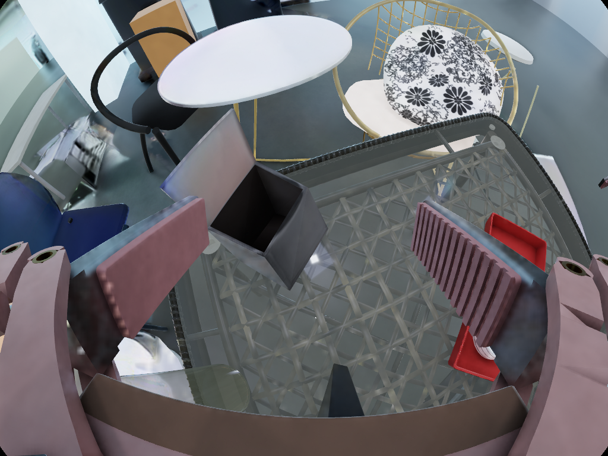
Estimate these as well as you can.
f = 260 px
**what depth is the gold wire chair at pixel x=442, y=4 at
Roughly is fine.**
49cm.

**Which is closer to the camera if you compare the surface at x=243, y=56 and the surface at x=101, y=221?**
The surface at x=243, y=56.

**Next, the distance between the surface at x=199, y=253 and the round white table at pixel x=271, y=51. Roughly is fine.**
58cm.

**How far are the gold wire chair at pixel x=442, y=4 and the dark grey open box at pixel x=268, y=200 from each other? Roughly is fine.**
82cm.

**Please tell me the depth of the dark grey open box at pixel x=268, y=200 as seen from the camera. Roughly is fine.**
28cm.

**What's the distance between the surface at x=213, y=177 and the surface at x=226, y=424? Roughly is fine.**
19cm.

